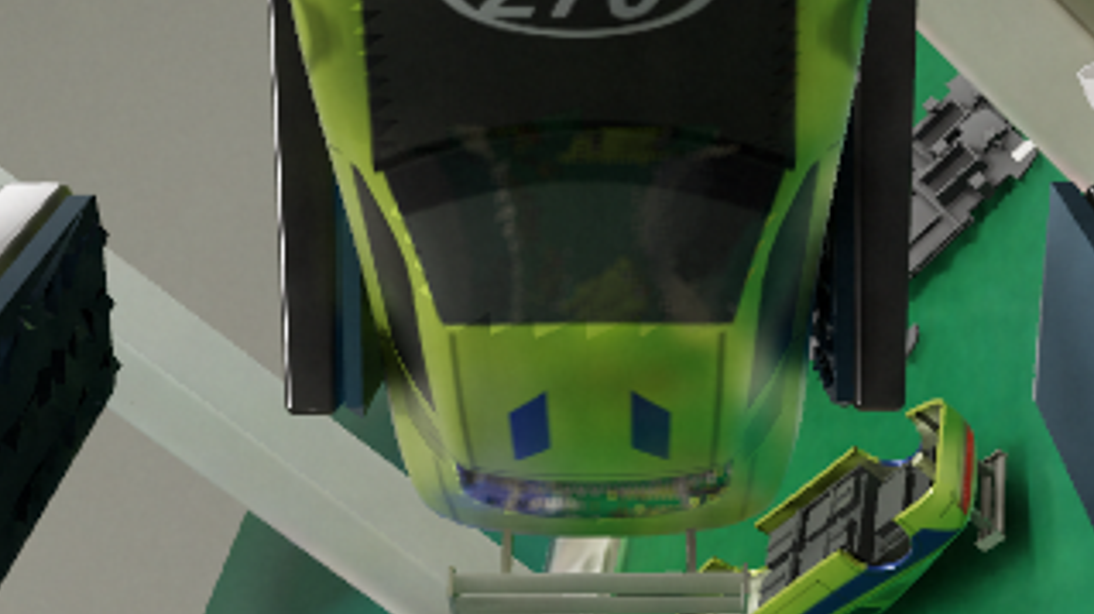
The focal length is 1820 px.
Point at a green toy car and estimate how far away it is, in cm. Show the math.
Position in the image: (595, 217)
Edge pixels: (322, 133), (847, 133)
Size in pixels = 847 − 322 = 525 px
Real size ≈ 5.2 cm
Depth = focal length × real size / size in pixels = 1820 × 5.2 / 525 = 18.0 cm
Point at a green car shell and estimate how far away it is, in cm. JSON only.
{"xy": [814, 540], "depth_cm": 63.8}
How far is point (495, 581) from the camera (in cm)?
24.4
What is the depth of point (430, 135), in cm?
17.6
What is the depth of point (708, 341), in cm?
18.9
